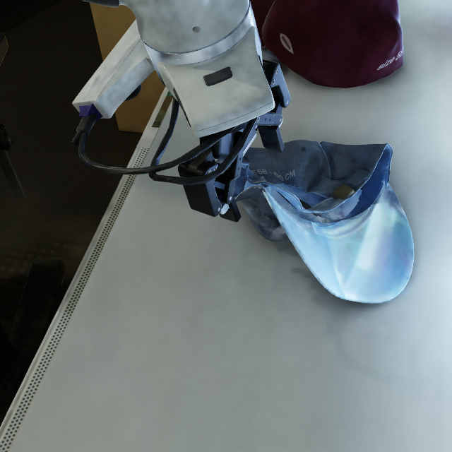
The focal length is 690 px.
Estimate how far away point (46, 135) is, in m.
2.119
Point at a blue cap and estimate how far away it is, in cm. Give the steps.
Pixel: (345, 190)
Edges: (248, 217), (408, 224)
Apparent span = √((408 - 248)² + (224 - 217)²) = 160 px
Actual span ≈ 17.0 cm
Depth = focal length · actual span / apparent span = 690 · 17.0 / 160 = 73.3 cm
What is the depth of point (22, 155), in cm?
206.5
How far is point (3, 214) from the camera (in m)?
1.901
